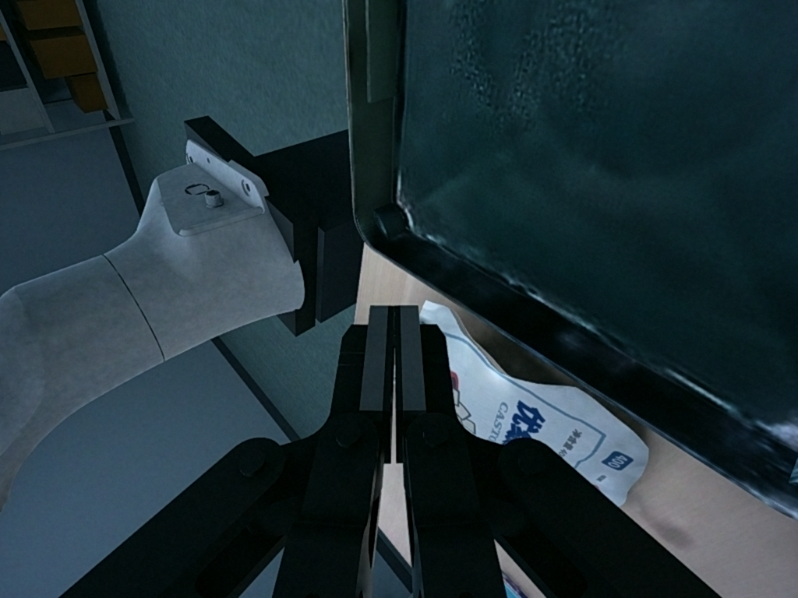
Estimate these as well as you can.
How far ahead of your fingertips is the surface at 699,113, counting only the way the gripper faces? Tell me briefly.
Answer:
8.2 cm along the approach axis.
Relative to the hand, does the surface at 792,180 fall on the left or right? Tell me briefly.
Answer:
Going by the photo, right.
How far forward is the surface at 530,406, measured from the fingertips along where the gripper points? Answer in a sentence.
Answer:
The surface at 530,406 is 7.1 cm ahead.
Left/right offset of the surface at 699,113 with respect to the end effector? Tell me briefly.
Answer:
11.2 cm right or so.
distance left right from fingers to the surface at 530,406? Tell me briefly.
Answer:
Best guess: 7.8 cm right.
fingertips to the surface at 792,180, forward component along the gripper's axis only? Tell me briefly.
Answer:
5.6 cm or so.
